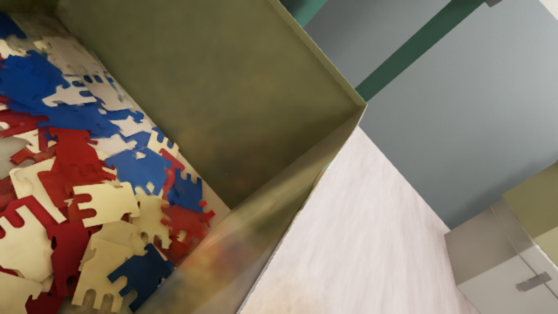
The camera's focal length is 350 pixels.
- Tell me the distance between the camera and the red plate located at (73, 215). In m, please. Answer in a sentence.
- It's 0.429 m away.
- What distance separates the red plate located at (73, 215) from the cream plate located at (91, 279) in m? Answer in a sentence.
- They're about 0.082 m apart.
- What depth does the camera see the cream plate located at (91, 279) at in m? Tell me briefly.
- Approximately 0.406 m.
- The blue plate located at (11, 27) is how far from point (375, 228) in m? Tell me briefly.
- Around 1.204 m, point to point.
- What's the distance from my viewpoint to the blue plate located at (11, 27) in m? Tell me briefly.
- 0.543 m, roughly.
